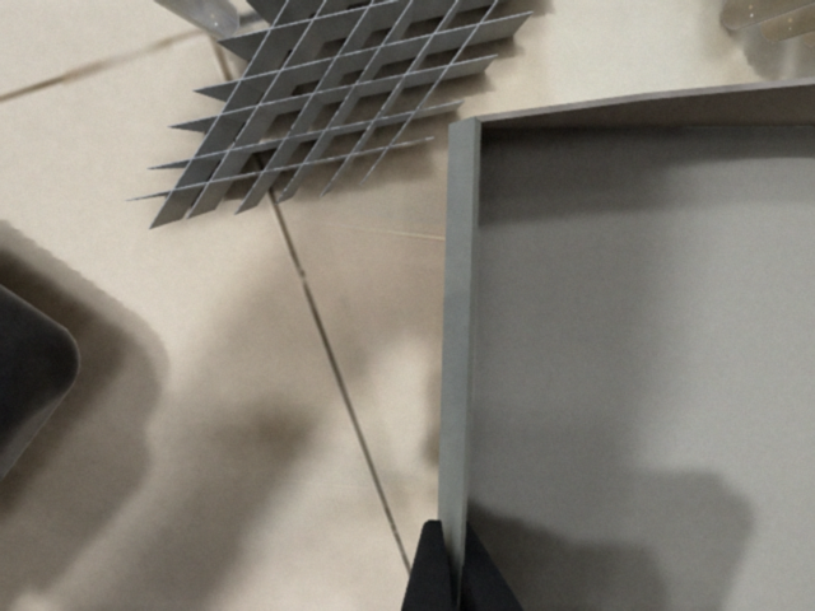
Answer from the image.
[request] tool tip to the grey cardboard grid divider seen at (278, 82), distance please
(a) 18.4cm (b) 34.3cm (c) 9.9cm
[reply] (a)
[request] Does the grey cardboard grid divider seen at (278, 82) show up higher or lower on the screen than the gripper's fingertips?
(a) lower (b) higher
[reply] (b)
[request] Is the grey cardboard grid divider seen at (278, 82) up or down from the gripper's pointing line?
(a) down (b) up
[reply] (b)
